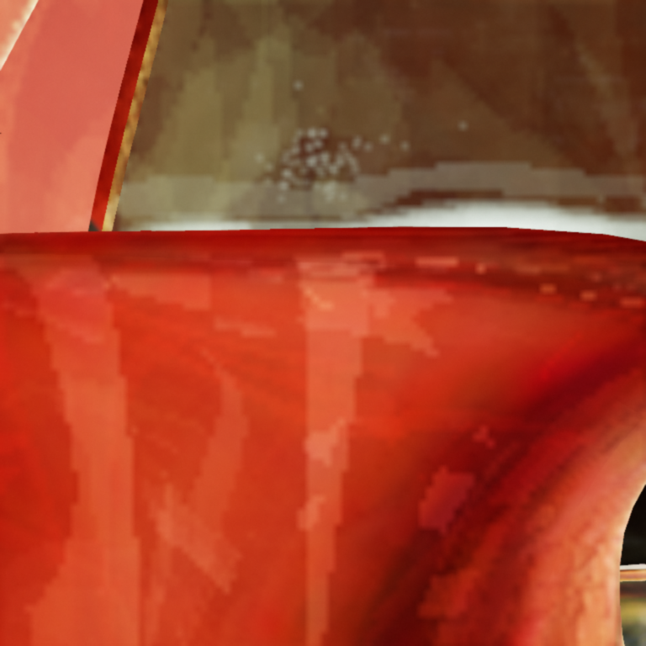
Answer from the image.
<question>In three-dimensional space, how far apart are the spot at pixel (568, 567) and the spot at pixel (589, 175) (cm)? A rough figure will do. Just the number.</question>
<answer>13</answer>
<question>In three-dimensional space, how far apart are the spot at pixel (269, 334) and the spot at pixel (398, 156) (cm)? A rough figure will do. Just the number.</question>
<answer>13</answer>
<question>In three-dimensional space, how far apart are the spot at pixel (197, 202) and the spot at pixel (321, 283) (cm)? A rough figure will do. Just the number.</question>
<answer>13</answer>
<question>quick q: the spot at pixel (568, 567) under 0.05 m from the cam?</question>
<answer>Yep.</answer>
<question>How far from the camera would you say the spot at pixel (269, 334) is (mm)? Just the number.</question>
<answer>31</answer>
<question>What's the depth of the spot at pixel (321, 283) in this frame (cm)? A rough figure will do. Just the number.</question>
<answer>3</answer>
